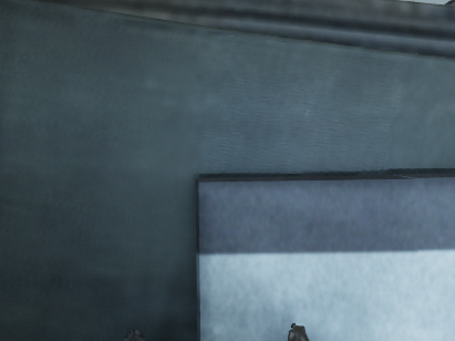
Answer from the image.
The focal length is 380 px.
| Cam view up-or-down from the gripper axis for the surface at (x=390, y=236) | up |
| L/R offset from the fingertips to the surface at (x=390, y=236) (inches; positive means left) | -2.2 |
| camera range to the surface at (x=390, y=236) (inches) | 4.8 |
